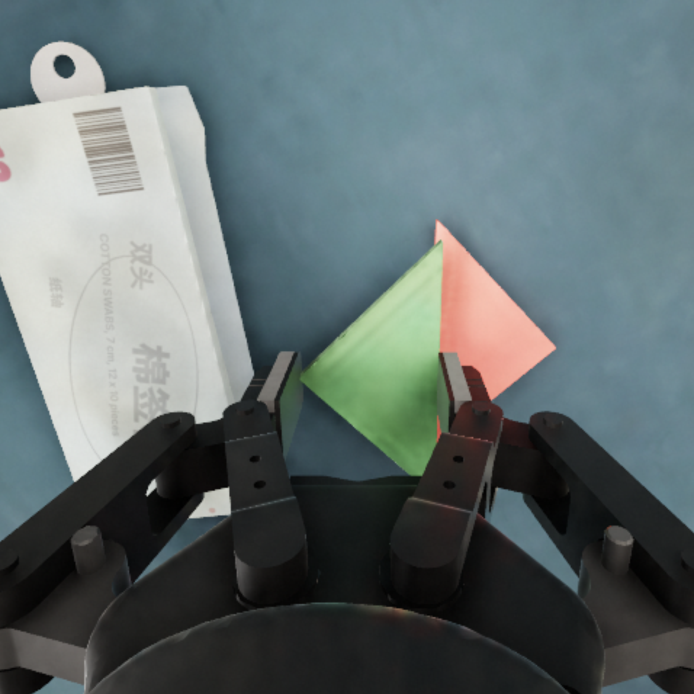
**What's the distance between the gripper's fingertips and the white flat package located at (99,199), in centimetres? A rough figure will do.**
12 cm

